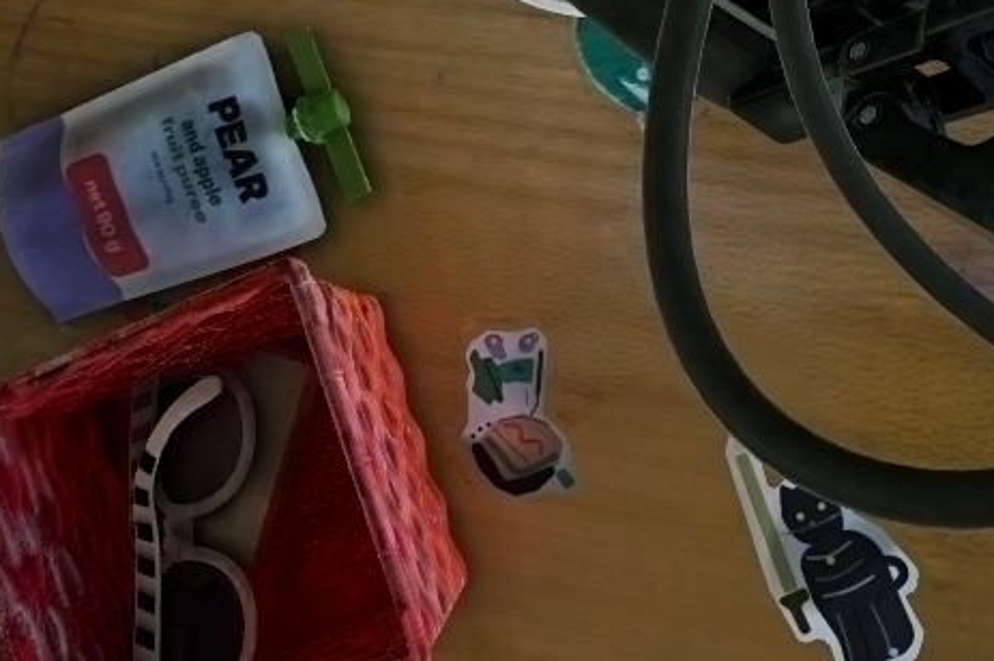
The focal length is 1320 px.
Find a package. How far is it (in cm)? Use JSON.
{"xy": [123, 217], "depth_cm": 48.2}
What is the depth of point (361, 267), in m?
0.491
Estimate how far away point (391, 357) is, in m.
0.479
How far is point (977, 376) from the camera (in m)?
0.456
